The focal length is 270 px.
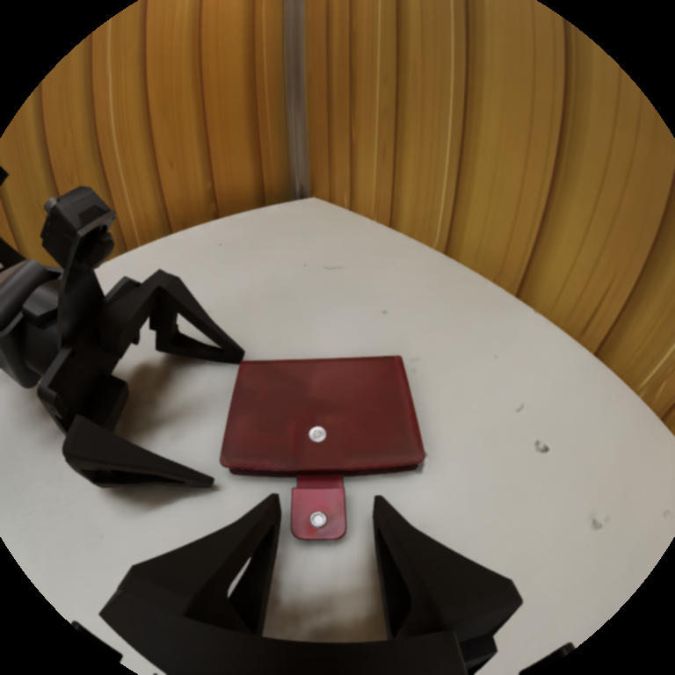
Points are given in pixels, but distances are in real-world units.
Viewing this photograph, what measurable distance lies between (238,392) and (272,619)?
0.131 m

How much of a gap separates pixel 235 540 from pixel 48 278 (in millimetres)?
204

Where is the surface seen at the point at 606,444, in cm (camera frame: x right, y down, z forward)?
(21.1, 8.4, 12.3)

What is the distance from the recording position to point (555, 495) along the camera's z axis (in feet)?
0.356

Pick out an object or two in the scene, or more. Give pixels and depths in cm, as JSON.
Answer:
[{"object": "red card holder", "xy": [264, 438], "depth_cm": 13.3}]

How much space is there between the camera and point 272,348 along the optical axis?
20.8cm

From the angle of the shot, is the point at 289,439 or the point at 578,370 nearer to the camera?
the point at 289,439

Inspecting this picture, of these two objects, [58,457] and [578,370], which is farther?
[578,370]

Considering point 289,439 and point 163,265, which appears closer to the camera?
point 289,439

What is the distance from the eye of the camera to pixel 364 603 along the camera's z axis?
8.2 centimetres

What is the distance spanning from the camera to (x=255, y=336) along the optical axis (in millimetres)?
219

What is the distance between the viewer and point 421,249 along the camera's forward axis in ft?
1.144

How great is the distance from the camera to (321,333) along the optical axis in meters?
0.221

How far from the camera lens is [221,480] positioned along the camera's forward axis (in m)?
0.129

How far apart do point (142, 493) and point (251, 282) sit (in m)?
0.232

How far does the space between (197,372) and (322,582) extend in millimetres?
167

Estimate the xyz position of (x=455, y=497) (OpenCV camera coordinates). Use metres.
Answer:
(0.065, 0.088, 0.121)

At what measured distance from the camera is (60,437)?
0.423ft
